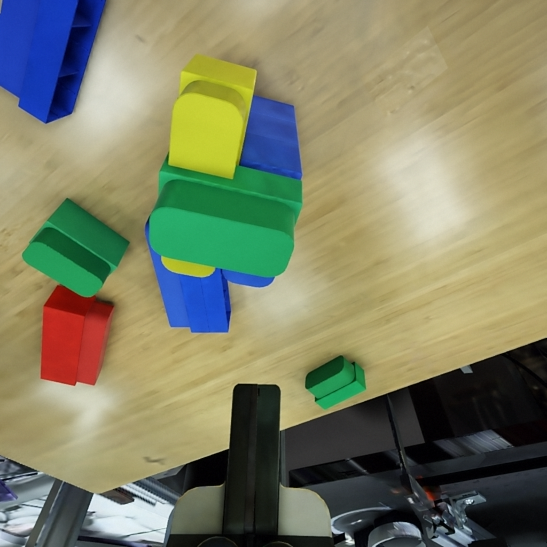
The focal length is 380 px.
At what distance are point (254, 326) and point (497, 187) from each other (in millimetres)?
268

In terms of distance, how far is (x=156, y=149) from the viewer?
29.6 cm

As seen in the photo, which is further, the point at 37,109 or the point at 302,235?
the point at 302,235

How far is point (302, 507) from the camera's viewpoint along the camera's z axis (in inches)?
3.51

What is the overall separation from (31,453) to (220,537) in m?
0.702

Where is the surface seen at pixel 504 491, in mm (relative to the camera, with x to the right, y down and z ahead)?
(324, 305, 534)

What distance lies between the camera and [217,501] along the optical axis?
9.0 centimetres

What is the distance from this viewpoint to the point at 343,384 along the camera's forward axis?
1.456ft

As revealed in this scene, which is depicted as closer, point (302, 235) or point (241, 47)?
point (241, 47)

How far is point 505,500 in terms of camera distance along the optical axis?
21.84 inches

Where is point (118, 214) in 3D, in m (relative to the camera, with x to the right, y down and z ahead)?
(-0.136, -0.052, 0.334)

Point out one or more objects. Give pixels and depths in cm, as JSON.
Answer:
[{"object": "blue block", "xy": [288, 131], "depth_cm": 22.9}, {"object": "green block", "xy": [191, 200], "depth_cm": 15.3}, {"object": "red block", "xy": [62, 343], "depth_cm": 39.6}, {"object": "small yellow block", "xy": [212, 124], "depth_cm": 15.3}]

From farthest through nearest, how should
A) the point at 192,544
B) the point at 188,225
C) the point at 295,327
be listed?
the point at 295,327 → the point at 188,225 → the point at 192,544

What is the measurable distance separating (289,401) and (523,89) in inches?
16.72

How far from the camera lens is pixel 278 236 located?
0.509 ft

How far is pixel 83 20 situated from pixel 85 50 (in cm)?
1.8

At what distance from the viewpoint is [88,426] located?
0.564 metres

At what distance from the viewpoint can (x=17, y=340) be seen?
1.447 ft
